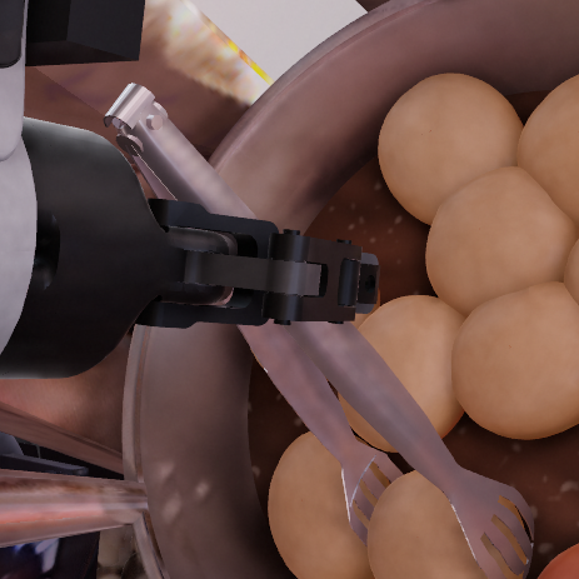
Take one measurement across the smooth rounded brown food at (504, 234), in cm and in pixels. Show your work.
True span ≈ 7.0 cm
Opposite edges: (426, 263), (563, 213)
Span in the image = sqrt((563 - 426)^2 + (263 - 213)^2) = 146 px
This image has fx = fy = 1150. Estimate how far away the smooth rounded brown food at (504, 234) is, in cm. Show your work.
Depth = focal length * true span / span in the image = 1150 * 7.0 / 146 = 55.1 cm
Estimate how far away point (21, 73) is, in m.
0.29
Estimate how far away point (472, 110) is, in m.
0.58
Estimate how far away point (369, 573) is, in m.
0.54
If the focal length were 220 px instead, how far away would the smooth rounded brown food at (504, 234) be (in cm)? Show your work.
Depth = focal length * true span / span in the image = 220 * 7.0 / 146 = 10.5 cm
